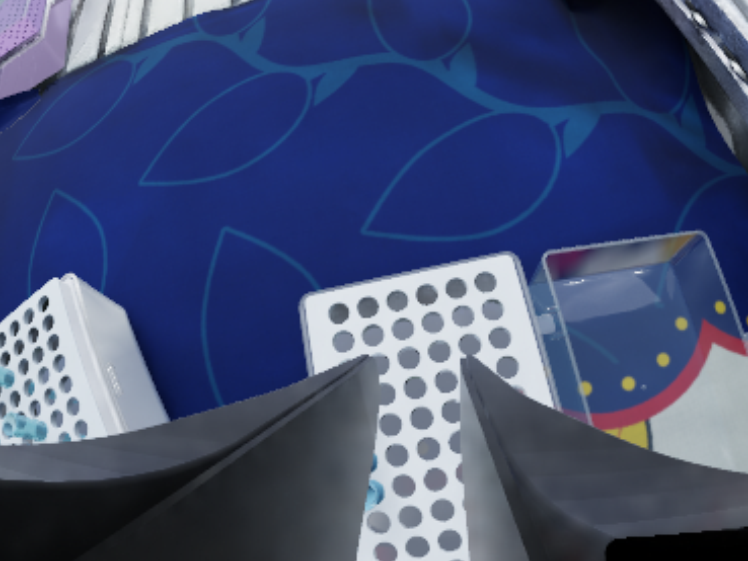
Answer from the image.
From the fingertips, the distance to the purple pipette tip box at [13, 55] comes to 42.5 centimeters.
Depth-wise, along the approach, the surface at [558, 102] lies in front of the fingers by 22.0 centimeters.
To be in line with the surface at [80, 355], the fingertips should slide 14.6 centimeters to the left.
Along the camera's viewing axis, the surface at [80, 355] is 17.2 centimeters out.
